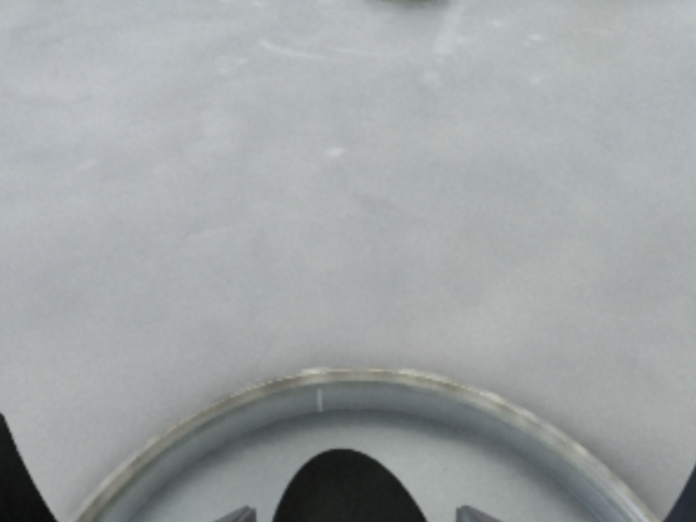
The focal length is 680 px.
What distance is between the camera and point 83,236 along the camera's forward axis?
0.29m

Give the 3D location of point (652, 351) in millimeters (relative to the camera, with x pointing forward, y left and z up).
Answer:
(242, -103, -28)

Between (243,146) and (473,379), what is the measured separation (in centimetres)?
16.3

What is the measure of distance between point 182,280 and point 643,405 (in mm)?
167

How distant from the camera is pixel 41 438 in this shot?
0.22m

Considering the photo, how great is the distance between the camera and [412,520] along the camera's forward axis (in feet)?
0.47

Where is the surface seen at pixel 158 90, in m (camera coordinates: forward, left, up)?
(0.368, 0.107, 0.098)

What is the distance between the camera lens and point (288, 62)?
38.8 centimetres

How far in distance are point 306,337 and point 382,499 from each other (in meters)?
0.11

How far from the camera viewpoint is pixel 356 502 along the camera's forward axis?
0.471 feet

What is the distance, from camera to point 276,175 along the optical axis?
1.027 feet

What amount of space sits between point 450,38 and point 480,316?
21.9cm

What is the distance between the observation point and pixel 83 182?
0.31 m

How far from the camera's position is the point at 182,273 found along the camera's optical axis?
270 millimetres

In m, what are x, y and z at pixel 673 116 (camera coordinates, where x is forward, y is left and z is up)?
(0.341, -0.165, 0.076)

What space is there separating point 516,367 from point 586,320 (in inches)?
1.38

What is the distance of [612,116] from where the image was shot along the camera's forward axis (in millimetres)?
342
